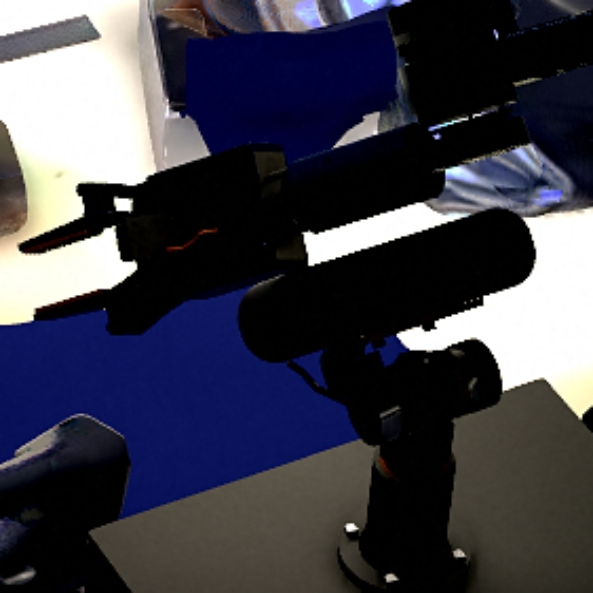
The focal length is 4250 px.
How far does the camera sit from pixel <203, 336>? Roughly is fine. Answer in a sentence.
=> Seen from the camera, pixel <203, 336> lies at a depth of 307 cm.
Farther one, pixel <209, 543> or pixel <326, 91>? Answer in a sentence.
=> In terms of distance to the camera, between pixel <209, 543> and pixel <326, 91> the larger belongs to pixel <326, 91>.
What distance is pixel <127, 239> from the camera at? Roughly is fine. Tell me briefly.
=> The camera sees pixel <127, 239> at a depth of 266 cm.
